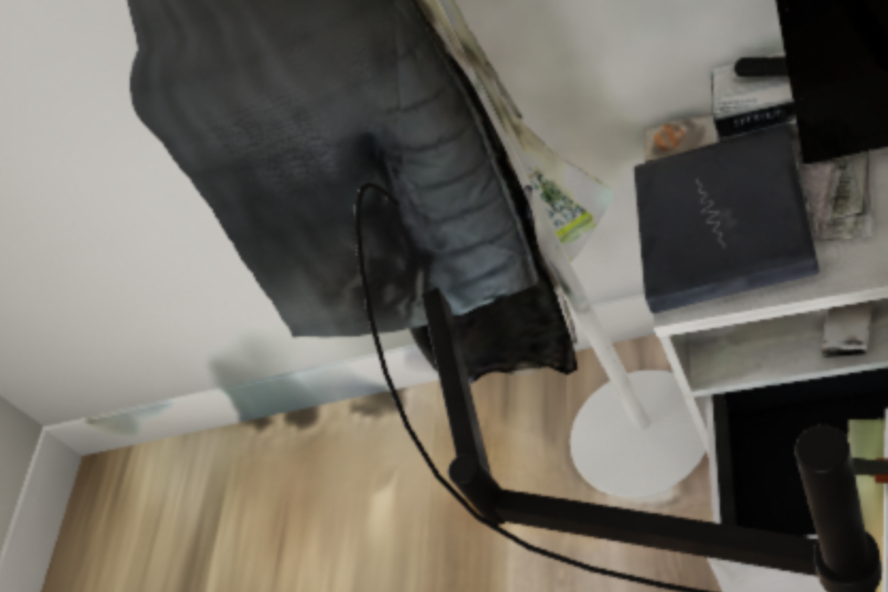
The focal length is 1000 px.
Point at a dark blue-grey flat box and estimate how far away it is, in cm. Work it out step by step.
Position in the image: (708, 243)
Edge pixels: (639, 238), (802, 198)
Size in pixels = √((802 − 639)² + (238 − 198)²) = 168 px
Actual size ≈ 27.2 cm
Distance from the camera = focal length × actual size ÷ size in pixels = 1000 × 27.2 ÷ 168 = 161.9 cm
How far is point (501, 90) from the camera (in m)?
1.51
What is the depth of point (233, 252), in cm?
212.5
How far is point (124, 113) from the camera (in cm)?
181.9
